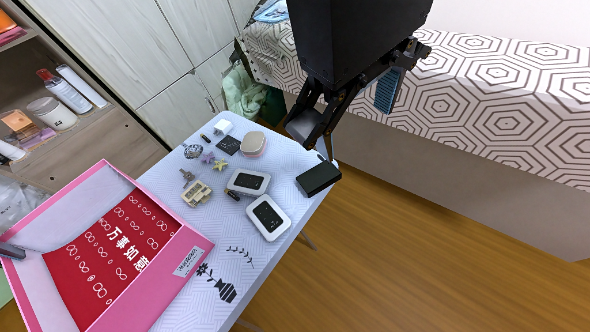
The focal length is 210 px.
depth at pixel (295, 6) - 11.8 cm.
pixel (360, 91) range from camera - 17.8 cm.
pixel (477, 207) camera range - 92.6 cm.
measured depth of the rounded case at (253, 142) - 51.0 cm.
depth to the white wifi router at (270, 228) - 38.7 cm.
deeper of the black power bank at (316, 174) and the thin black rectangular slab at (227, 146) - The thin black rectangular slab.
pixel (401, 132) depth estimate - 88.3 cm.
